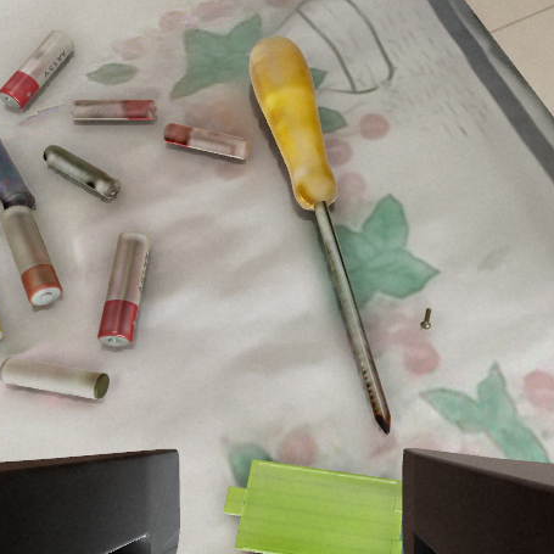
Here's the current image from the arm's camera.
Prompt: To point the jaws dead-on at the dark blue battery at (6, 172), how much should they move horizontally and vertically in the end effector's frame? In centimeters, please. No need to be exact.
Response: 15 cm left; 5 cm up

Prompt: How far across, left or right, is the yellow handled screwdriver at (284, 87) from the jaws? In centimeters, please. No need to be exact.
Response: 2 cm left

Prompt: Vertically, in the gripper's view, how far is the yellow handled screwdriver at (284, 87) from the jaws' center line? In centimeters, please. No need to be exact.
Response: 9 cm up

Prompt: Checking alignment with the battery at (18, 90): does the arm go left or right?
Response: left

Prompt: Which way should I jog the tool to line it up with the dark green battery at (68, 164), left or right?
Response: left

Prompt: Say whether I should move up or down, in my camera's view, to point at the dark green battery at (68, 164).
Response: up

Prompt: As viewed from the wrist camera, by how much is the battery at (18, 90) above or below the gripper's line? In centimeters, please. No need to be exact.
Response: 9 cm up

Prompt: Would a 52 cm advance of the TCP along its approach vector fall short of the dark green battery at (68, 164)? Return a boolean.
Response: false

